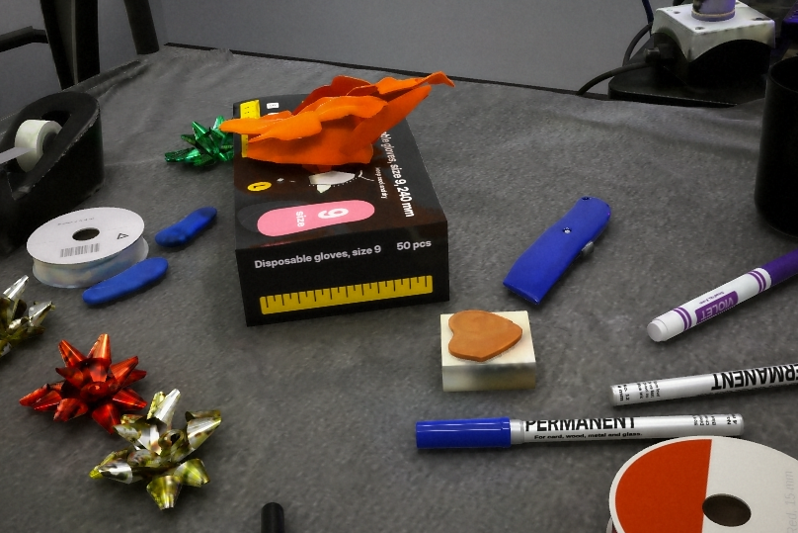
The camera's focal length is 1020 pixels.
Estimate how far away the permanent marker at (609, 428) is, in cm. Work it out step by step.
Actual size ≈ 11.6 cm
Edges: (510, 431), (743, 425)
Size in pixels = √((743 - 510)² + (431 - 425)²) = 233 px
Distance = focal length × actual size / size in pixels = 1020 × 11.6 / 233 = 50.8 cm
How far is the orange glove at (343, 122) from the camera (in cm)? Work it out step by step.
Actual size ≈ 14.4 cm
Edges: (253, 159), (451, 80)
Size in pixels = √((451 - 253)² + (159 - 80)²) = 213 px
Distance = focal length × actual size / size in pixels = 1020 × 14.4 / 213 = 69.0 cm
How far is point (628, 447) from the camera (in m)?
0.52
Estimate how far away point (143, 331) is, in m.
0.65
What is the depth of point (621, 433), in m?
0.52
